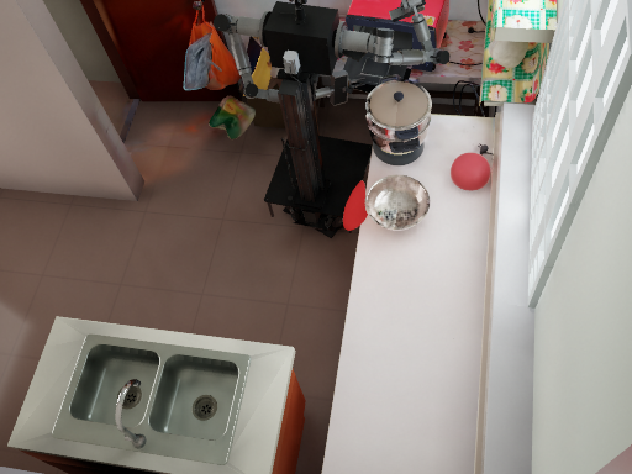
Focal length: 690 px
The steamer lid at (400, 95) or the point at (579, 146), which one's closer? The point at (579, 146).
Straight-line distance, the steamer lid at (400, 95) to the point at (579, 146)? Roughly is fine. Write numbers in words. One hundred eighteen centimetres.
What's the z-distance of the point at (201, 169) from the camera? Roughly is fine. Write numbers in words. Four hundred thirty-six centimetres.
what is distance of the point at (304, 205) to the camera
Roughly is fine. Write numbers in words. Three hundred seventy-five centimetres.
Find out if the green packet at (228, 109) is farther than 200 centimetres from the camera Yes.
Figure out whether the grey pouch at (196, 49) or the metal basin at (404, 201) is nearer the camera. The metal basin.
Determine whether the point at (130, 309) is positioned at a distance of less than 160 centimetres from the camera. No.
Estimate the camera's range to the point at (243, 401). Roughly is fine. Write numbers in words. Two hundred eighty-one centimetres.
